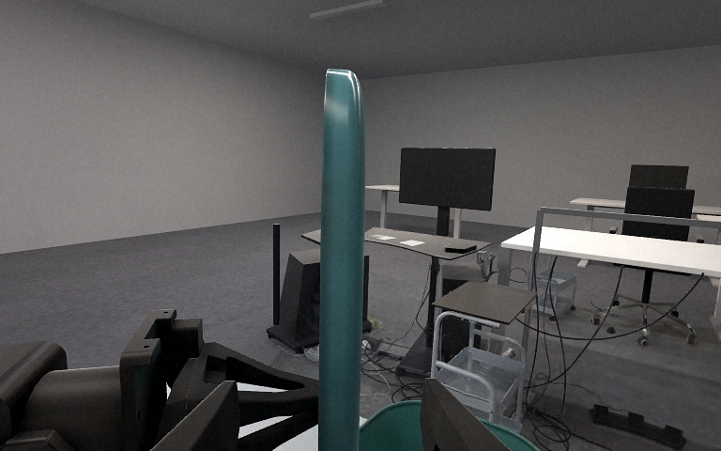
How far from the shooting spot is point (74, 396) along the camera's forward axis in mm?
204

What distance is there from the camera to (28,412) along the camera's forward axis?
0.641 ft

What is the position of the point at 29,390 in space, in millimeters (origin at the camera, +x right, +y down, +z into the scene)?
(-157, 78, 201)

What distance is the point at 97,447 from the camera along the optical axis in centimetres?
19.7

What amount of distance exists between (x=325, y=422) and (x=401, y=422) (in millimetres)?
382

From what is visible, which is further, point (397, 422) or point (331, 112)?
point (397, 422)

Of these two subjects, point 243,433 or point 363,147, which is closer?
point 363,147

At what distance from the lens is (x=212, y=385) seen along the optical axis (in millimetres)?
214

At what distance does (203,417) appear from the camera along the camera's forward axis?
0.271ft

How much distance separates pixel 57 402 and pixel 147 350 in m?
0.052

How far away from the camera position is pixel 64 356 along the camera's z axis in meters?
0.237

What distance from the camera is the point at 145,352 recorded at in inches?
7.65

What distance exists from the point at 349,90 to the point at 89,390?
0.644 feet

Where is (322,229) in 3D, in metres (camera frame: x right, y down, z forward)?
(-0.009, 0.001, 0.104)

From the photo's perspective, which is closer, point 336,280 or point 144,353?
point 336,280

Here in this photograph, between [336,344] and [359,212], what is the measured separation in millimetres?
34

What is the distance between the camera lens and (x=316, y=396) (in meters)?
0.238
